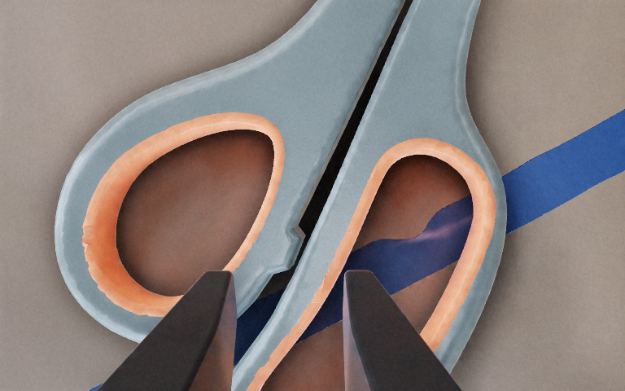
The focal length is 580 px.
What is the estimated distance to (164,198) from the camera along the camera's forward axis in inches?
4.65

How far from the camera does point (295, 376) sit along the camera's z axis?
0.12 m

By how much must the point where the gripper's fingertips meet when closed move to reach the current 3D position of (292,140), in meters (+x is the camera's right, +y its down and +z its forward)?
(0.000, -0.026, 0.013)

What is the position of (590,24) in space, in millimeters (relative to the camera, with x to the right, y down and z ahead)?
(53, -33, 110)

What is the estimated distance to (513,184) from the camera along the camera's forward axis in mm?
111

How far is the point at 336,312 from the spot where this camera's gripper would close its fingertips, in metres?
0.03

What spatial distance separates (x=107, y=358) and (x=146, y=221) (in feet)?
0.10

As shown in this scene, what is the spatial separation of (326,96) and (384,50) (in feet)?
0.06

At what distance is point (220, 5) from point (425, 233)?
0.202 feet

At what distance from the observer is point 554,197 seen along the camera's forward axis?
0.11 m

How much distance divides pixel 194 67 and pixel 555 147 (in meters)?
0.07

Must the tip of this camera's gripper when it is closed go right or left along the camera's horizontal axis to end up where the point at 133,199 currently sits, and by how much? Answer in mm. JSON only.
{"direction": "left", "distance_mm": 33}

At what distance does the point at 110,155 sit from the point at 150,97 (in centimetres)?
1.3

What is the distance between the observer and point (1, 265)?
0.12 meters

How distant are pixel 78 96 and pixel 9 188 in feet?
0.08

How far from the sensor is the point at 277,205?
0.10 m

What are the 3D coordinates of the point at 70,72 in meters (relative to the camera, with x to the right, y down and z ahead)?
(-0.050, -0.025, 0.120)

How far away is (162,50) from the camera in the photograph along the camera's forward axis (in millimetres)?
118

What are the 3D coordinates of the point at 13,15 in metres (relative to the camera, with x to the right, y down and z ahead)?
(-0.063, -0.038, 0.121)

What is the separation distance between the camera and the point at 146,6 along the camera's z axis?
0.12 meters

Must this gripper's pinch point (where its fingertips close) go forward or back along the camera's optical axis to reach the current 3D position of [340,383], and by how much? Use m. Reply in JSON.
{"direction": "forward", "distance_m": 0.024}

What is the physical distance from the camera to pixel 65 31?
12.0 cm
